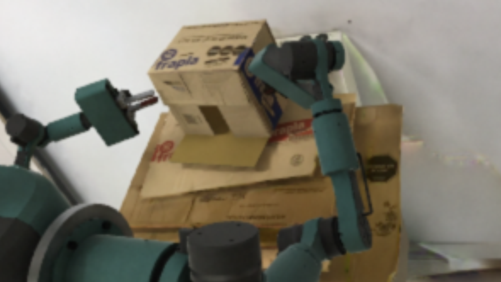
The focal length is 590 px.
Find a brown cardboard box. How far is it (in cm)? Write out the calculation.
Location: (231, 107)
Edge pixels: (204, 24), (234, 166)
Size in pixels = √((234 - 204)² + (166 - 24)²) = 145 px
Real size ≈ 33.5 cm
Depth = focal length × real size / size in pixels = 590 × 33.5 / 145 = 136.3 cm
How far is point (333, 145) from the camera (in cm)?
89.6
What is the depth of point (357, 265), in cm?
110.8
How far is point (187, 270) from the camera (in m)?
0.603
